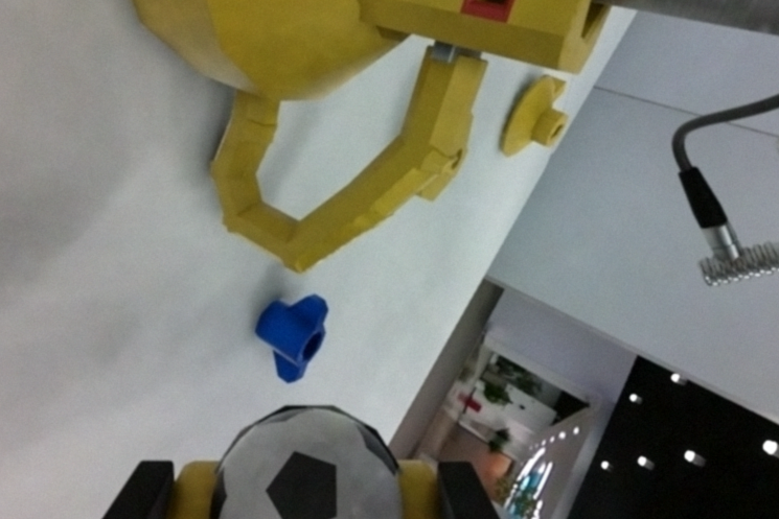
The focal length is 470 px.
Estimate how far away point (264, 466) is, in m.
0.091
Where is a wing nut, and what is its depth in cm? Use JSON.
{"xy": [303, 328], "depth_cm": 18.3}
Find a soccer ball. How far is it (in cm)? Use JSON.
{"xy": [285, 498], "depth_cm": 8.7}
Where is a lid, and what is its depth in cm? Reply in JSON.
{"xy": [546, 130], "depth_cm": 38.7}
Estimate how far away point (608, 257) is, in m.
0.706
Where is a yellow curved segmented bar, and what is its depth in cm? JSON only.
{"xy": [437, 113], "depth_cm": 8.7}
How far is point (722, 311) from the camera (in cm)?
63.7
